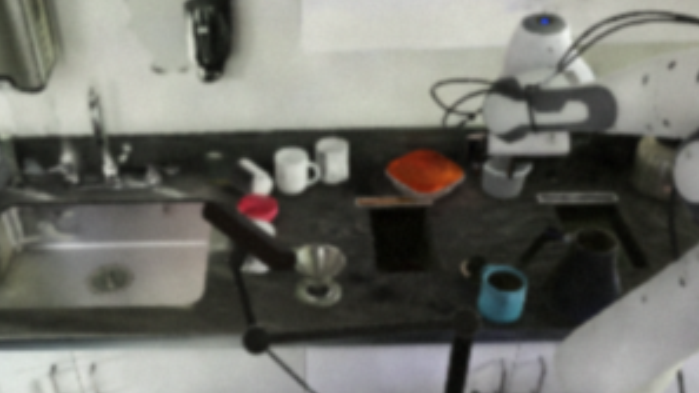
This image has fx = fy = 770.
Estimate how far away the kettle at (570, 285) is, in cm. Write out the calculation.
Physical size ≈ 17.0 cm
Endpoints: (570, 232), (570, 320)
Size in the image = 320 - 232 = 88 px
Depth = focal length × physical size / size in the image = 770 × 17.0 / 88 = 148.8 cm
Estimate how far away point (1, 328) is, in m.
1.563
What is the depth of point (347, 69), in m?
1.832
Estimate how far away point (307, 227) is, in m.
1.789
